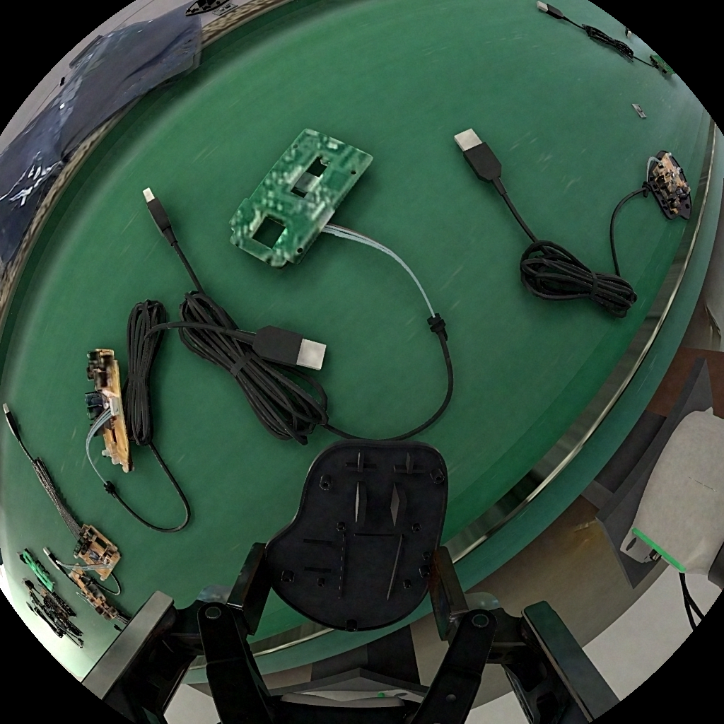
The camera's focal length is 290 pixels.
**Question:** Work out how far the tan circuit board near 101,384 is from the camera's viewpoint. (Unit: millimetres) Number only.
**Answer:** 127

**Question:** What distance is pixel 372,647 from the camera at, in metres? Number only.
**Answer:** 0.260

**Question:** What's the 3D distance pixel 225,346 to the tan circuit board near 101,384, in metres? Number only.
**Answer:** 0.092

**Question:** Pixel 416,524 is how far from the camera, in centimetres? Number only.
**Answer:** 9.7

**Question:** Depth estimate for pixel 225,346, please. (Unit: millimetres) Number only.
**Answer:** 131

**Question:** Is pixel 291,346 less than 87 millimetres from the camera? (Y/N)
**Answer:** N

